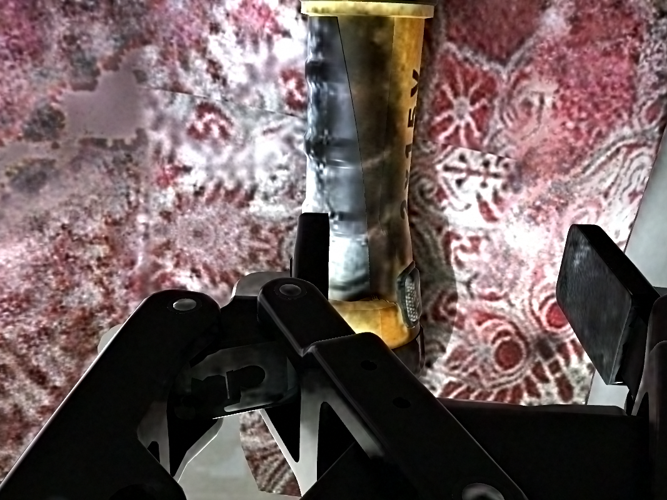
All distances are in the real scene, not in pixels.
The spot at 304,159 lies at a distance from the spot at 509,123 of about 3 in.
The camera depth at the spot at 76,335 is 11 in.
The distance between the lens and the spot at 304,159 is 11 in.
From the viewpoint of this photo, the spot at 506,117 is 11 in away.
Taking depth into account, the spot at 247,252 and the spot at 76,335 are 3 in apart.
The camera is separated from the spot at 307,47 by 11 in.
